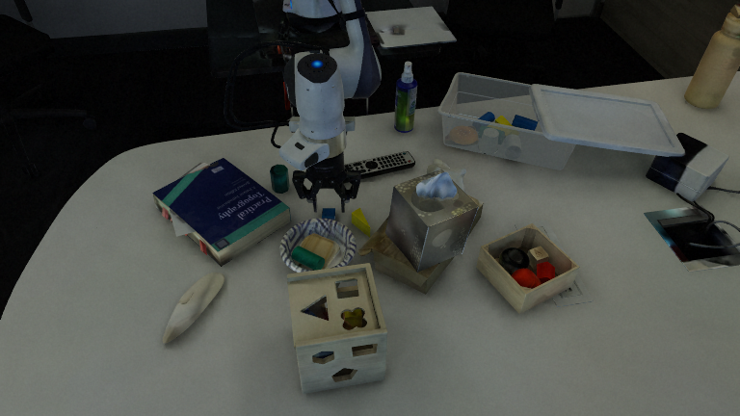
Prompt: i need the depth for the blue book near (x=246, y=211)
A: 242.3 cm
B: 115.4 cm
C: 1068.9 cm
D: 508.9 cm
Response: B

Prompt: What depth would a depth sensor at the camera report for the wooden shape sorter cube near (x=363, y=355)?
A: 271.5 cm
B: 86.3 cm
C: 153.0 cm
D: 481.7 cm
Response: B

Prompt: Which one is farther, camera-wise: the spot at (x=698, y=293) or the spot at (x=481, y=32)?
A: the spot at (x=698, y=293)
B: the spot at (x=481, y=32)
Response: B

Prompt: camera to the wooden box near (x=519, y=299) distance pls
A: 230.0 cm
B: 100.9 cm
C: 152.3 cm
Response: B

